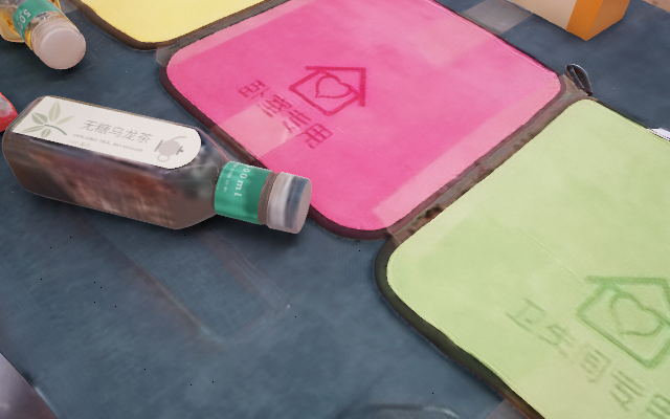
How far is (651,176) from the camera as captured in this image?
0.467m

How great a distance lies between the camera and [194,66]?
1.744 feet

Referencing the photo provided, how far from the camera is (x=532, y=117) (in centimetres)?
50.7

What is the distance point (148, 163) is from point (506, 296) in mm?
251

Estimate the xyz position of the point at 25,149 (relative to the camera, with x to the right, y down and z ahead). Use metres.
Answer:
(-0.204, -0.040, 0.383)

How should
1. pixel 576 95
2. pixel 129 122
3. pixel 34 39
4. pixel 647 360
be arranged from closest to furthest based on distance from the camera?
pixel 647 360
pixel 129 122
pixel 34 39
pixel 576 95

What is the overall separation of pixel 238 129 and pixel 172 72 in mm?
99

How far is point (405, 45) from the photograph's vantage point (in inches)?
22.36

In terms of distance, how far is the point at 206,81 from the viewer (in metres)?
0.518

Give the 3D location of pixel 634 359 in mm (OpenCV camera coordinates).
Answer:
(187, 94, 362)

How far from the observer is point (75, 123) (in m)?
0.394

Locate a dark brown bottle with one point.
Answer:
[74,138]

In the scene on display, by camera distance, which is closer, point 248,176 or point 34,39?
point 248,176

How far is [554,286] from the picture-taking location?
394mm

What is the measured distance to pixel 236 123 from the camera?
48.4 cm

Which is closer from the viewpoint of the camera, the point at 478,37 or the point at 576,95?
the point at 576,95

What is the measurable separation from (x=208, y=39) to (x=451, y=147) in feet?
0.852
